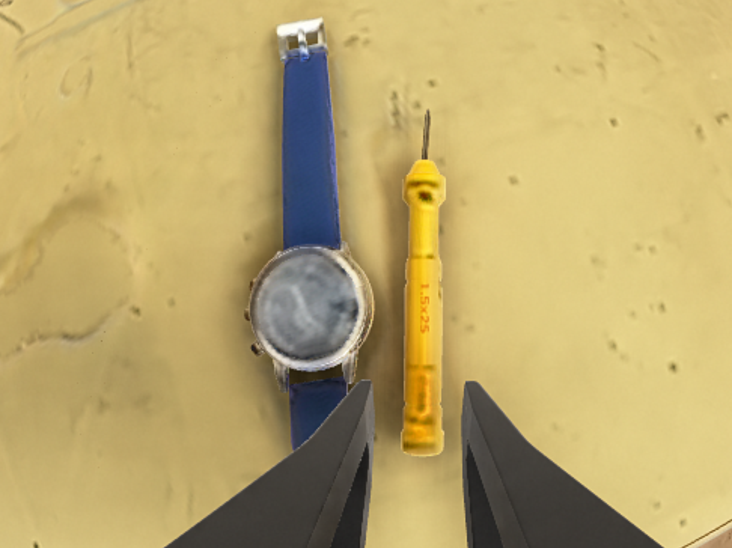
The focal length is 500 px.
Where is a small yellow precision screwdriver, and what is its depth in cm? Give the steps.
Location: (417, 190)
Edges: (422, 455), (424, 128)
Size in the image = √((424 − 422)² + (455 − 128)²) = 327 px
Physical size ≈ 9.0 cm
Distance from the camera = focal length × physical size ÷ size in the image = 500 × 9.0 ÷ 327 = 13.8 cm
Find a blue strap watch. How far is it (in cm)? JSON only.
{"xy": [333, 292], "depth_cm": 12.8}
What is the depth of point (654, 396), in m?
0.135
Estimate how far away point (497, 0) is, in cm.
13.9
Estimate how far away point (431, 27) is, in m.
0.139
